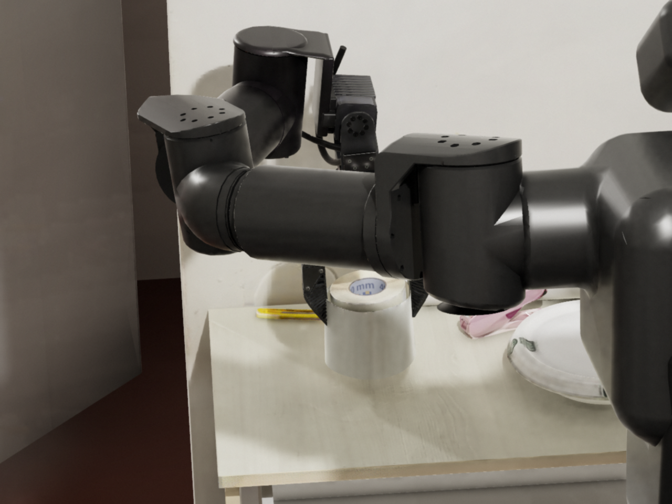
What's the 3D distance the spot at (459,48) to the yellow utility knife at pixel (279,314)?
Best guess: 1.2 ft.
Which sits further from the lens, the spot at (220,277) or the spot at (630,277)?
It's the spot at (220,277).
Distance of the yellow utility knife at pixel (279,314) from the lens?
It's roughly 8.3 ft from the lens.
